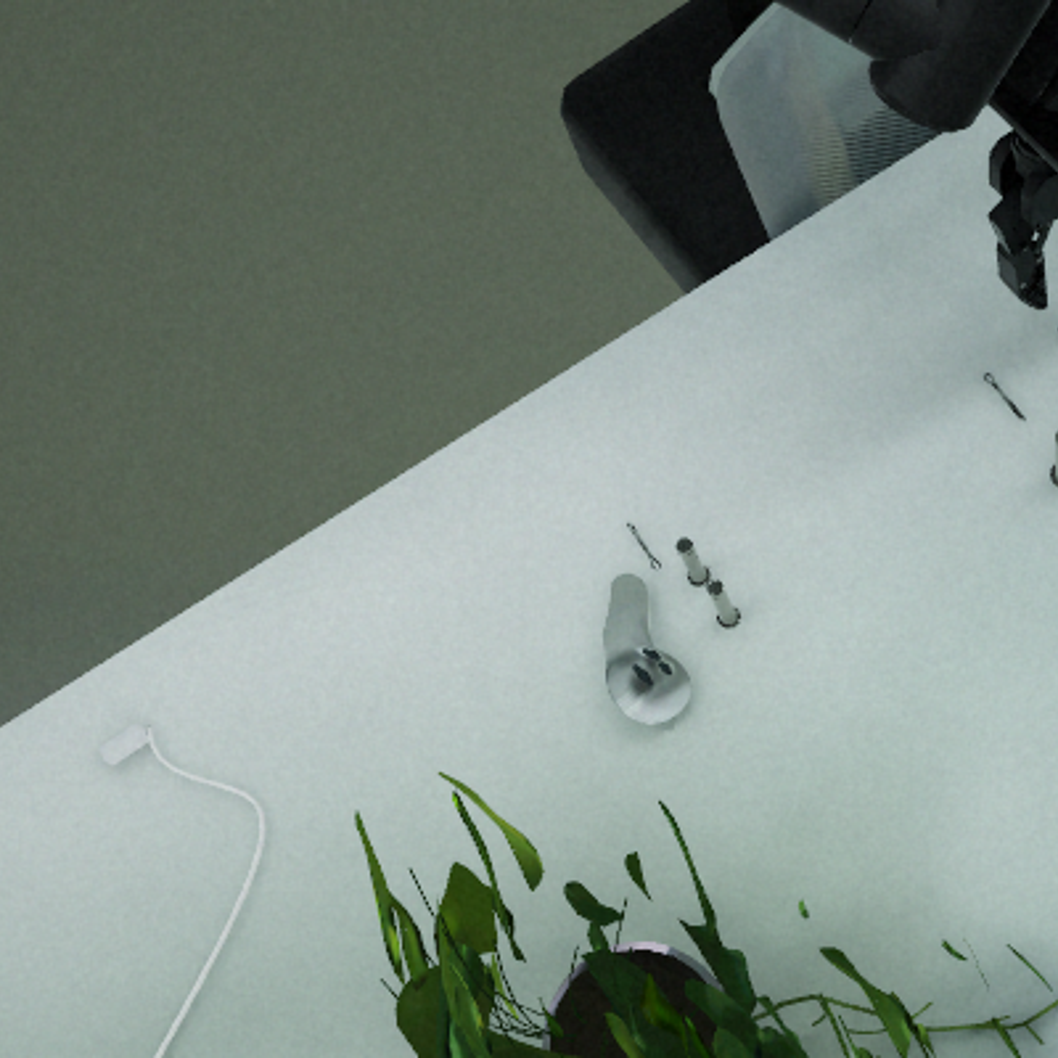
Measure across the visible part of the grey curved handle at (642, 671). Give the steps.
True span ~ 10.5 cm
Edges: (610, 603), (666, 720)
Span in the image = sqrt((666 - 610)**2 + (720 - 603)**2) = 130 px
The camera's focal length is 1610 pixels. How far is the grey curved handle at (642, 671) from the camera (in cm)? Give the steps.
Distance = focal length * true span / span in the image = 1610 * 10.5 / 130 = 130.0 cm
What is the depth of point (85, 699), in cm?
144.3
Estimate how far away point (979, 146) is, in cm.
142.1
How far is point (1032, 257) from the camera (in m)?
1.183
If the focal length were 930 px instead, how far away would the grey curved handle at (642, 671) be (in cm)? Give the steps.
Distance = focal length * true span / span in the image = 930 * 10.5 / 130 = 75.1 cm
